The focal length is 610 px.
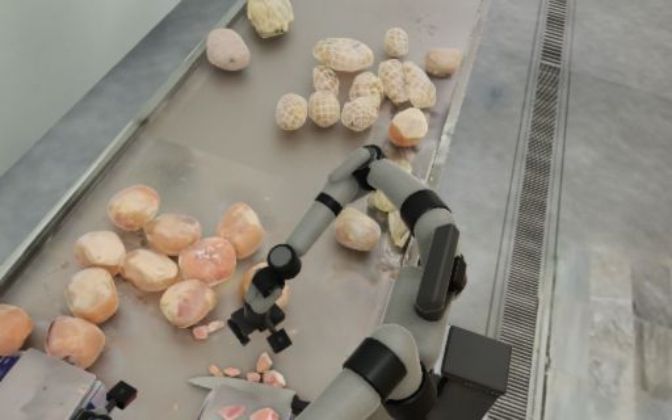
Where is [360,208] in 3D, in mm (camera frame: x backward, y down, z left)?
(-1963, -6, -79)

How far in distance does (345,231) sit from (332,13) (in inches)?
52.89

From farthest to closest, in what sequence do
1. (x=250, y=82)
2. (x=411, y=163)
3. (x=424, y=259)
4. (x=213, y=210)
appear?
(x=250, y=82) → (x=411, y=163) → (x=213, y=210) → (x=424, y=259)

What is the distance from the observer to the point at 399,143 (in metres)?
2.138

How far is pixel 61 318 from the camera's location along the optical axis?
58.31 inches

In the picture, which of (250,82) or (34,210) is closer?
(250,82)

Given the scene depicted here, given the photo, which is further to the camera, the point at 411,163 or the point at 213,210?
the point at 411,163

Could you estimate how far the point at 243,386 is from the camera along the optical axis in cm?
149.9

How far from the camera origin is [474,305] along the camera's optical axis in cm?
276.0

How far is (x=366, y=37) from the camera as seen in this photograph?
2636 millimetres

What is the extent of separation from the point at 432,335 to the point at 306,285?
712mm

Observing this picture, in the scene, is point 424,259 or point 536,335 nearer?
point 424,259

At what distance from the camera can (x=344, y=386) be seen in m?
0.918

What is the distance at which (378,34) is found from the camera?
2662 mm

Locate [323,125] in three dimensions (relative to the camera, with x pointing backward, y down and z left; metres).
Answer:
(-2.151, -0.301, 0.044)

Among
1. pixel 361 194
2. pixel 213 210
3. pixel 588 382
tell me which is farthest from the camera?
pixel 588 382

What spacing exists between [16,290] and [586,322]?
7.657 feet

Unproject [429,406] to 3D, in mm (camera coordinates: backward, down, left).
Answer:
(-1014, 329, -157)

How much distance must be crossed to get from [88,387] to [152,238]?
1.515 feet

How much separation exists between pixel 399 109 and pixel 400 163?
0.330 metres

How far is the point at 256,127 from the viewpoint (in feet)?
7.068

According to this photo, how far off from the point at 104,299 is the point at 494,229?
6.880ft

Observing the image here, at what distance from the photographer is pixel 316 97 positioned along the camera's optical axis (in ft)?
7.069
